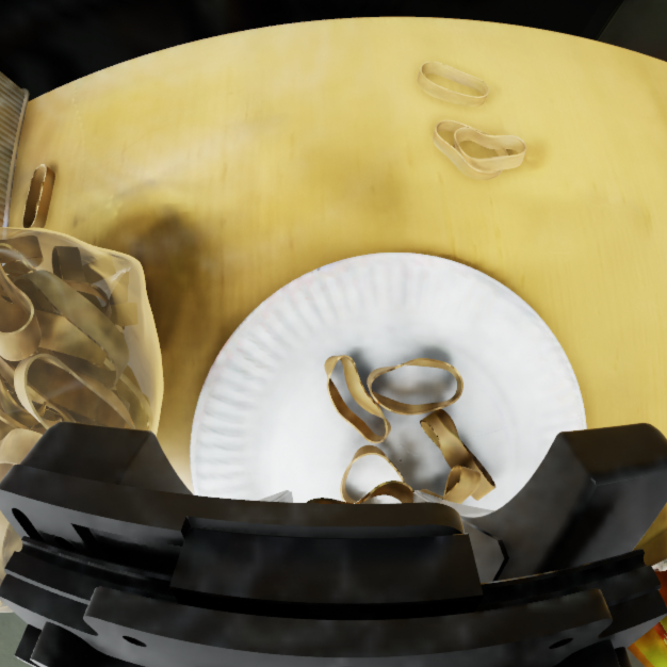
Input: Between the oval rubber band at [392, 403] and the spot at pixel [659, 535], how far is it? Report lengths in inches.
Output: 9
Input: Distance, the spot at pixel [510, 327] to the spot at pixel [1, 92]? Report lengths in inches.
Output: 18
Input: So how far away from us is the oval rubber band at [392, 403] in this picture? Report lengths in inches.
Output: 8
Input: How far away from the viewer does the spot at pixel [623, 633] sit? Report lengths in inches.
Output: 1
